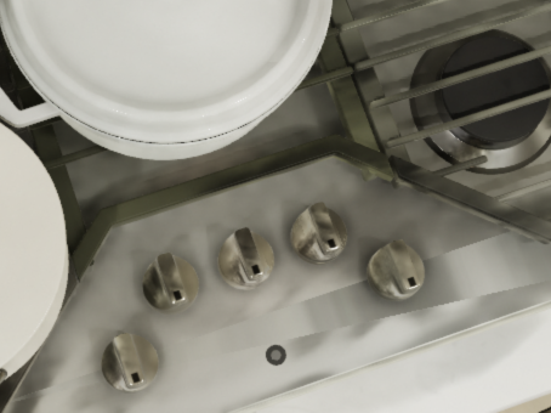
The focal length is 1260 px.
> Edge to edge, how wide is the hob knob located at (x=239, y=255)?
A. 8.6 centimetres B. 16.9 centimetres C. 4.4 centimetres D. 2.3 centimetres
C.
